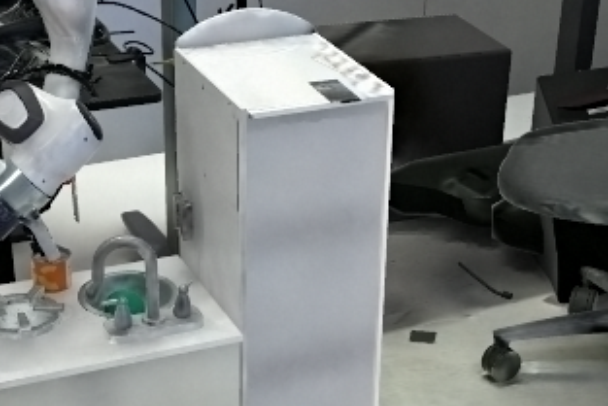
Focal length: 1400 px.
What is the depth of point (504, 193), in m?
2.743
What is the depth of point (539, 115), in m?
3.409
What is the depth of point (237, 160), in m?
2.111
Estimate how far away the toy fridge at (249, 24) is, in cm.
243.5
